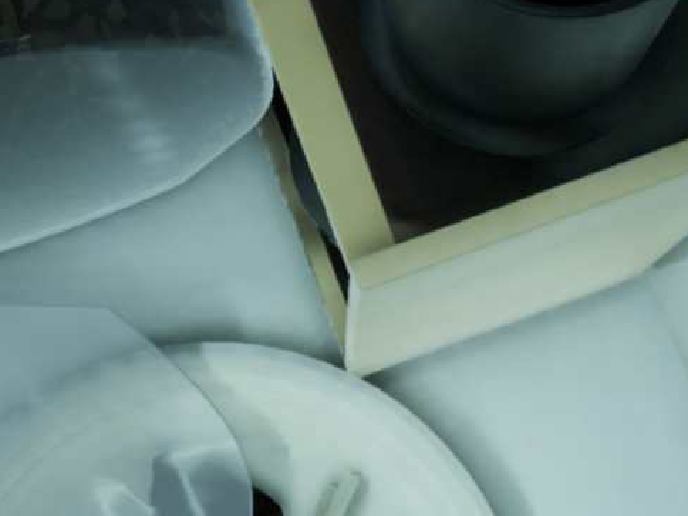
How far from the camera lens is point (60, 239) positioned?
531mm

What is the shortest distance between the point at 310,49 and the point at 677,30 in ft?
0.30

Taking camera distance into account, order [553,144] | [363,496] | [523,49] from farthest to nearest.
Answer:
[363,496] → [553,144] → [523,49]

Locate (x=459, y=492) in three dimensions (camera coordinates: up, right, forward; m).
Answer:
(-0.085, 0.042, 0.491)

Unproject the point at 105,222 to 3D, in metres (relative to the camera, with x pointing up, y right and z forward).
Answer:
(0.014, -0.093, 0.533)

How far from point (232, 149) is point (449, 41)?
0.25 meters

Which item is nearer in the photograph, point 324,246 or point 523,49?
point 523,49

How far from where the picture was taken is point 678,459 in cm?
51.7

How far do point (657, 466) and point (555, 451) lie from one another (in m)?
0.04

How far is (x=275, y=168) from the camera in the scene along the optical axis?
1.729 ft

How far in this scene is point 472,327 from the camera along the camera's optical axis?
490 millimetres

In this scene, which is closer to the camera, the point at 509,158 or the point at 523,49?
the point at 523,49

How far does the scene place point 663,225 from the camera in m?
0.41

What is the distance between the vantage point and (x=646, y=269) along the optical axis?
1.733 ft

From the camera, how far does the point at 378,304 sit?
355 mm

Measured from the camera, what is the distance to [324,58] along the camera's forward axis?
34.4 centimetres

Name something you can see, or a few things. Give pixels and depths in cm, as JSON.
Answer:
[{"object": "wooden organizer", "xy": [509, 240], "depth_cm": 33.1}, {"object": "wooden utensil", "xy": [348, 488], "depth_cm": 50.4}]

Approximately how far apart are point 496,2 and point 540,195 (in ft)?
0.26
